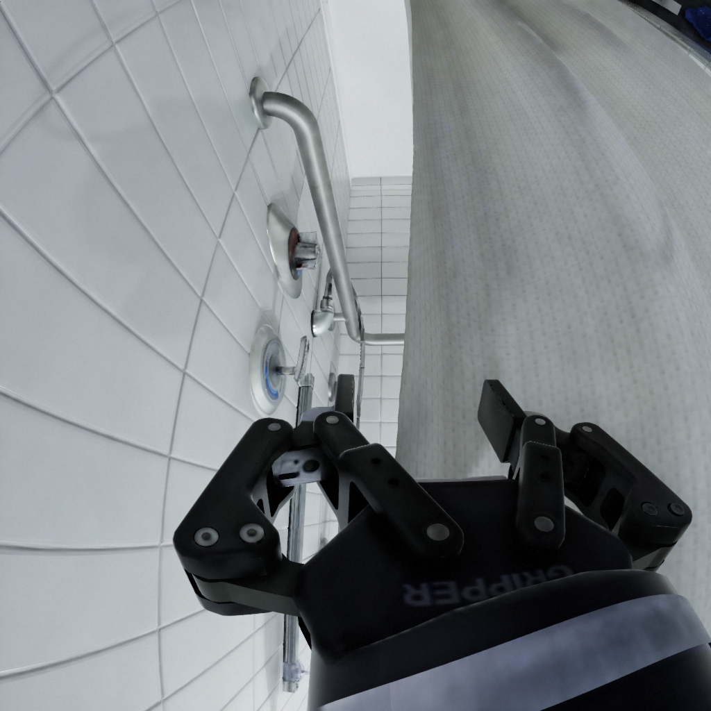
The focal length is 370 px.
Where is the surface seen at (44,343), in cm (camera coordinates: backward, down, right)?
(-14.4, -0.6, -16.4)

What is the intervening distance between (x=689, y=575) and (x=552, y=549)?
0.148 m

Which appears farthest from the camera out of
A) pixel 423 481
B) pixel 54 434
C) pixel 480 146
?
pixel 480 146

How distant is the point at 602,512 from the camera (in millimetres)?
98

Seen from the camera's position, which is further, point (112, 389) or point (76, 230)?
point (112, 389)

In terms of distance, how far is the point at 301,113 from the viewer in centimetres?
43.6

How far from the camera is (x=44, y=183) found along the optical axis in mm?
130

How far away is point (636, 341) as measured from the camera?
0.166 meters

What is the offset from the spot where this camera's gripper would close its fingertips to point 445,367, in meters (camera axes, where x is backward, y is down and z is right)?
(-0.045, -0.009, 0.025)

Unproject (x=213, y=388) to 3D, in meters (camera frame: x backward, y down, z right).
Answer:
(-0.347, 0.033, -0.142)

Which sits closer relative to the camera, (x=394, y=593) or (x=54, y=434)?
(x=394, y=593)

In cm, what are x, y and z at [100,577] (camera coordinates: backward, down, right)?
(-16.2, 14.0, -16.1)

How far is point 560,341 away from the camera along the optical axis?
0.691 feet

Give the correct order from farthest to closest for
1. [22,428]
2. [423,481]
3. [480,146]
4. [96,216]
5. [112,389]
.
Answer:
[480,146]
[112,389]
[96,216]
[22,428]
[423,481]

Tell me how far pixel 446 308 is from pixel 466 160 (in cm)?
18.6

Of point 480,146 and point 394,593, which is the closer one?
point 394,593

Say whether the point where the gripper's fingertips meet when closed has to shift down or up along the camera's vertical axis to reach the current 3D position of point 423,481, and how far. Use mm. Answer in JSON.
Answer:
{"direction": "down", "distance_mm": 18}

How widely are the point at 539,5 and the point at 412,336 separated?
813mm

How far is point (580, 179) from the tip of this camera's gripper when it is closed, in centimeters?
20.4

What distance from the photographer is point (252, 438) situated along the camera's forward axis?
0.105 m

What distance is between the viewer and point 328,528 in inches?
37.44

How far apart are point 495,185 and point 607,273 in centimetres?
14.7

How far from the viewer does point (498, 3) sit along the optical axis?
1.291ft

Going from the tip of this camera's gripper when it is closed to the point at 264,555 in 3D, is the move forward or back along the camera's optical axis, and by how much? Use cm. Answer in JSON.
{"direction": "back", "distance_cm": 10.2}

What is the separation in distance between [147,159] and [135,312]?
0.118 meters

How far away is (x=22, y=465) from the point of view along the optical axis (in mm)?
123

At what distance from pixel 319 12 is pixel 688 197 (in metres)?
1.103
